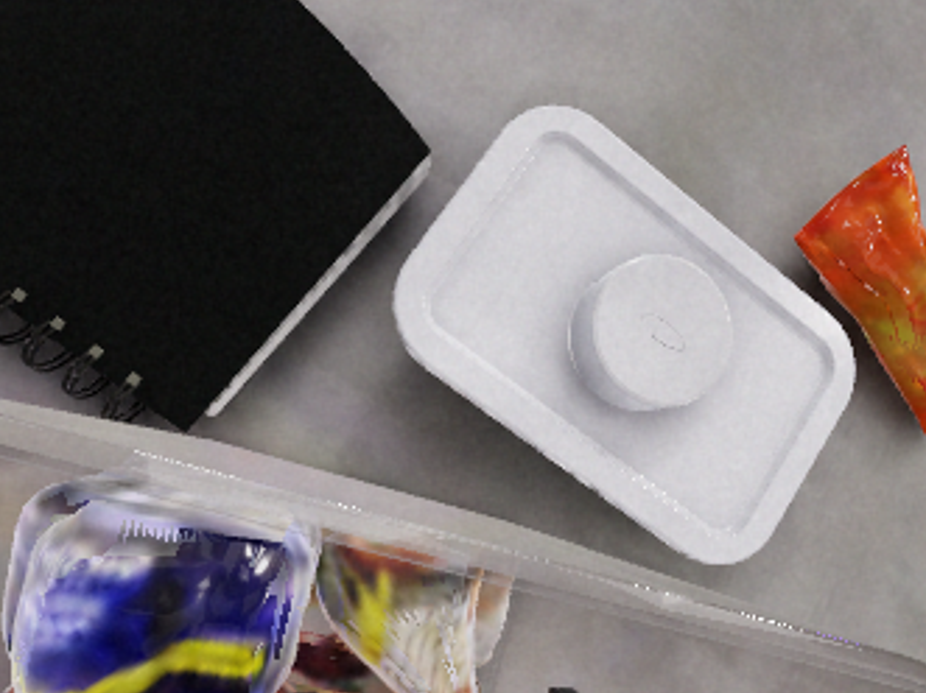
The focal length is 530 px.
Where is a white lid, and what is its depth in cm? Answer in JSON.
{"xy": [661, 342], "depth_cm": 16.7}
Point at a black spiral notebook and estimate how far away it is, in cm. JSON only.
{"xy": [202, 238], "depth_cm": 17.1}
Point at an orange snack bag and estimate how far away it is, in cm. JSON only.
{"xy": [891, 252], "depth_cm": 20.8}
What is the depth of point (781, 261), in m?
0.23
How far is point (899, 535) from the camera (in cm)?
23.7
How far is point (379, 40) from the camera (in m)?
0.21
